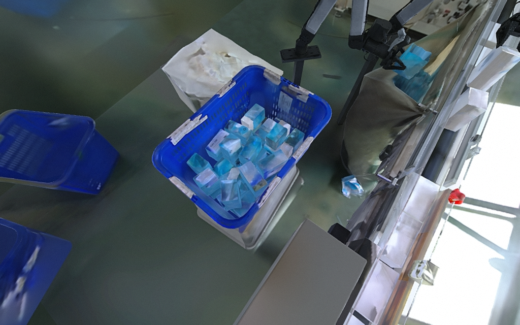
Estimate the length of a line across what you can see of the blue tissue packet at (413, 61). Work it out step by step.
Actual span ≈ 10.5 cm
Edges: (401, 55), (422, 67)
Apparent span = √((422 − 401)² + (67 − 55)²) = 24 px
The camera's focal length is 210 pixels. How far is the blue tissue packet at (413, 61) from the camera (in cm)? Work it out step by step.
Distance from the camera = focal length × actual span ÷ apparent span = 210 × 10.5 ÷ 24 = 91.9 cm
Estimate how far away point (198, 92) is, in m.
1.549
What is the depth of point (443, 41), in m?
1.031
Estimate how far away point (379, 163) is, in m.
1.312
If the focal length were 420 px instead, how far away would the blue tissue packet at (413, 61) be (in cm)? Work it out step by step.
Distance from the camera = focal length × actual span ÷ apparent span = 420 × 10.5 ÷ 24 = 183.8 cm
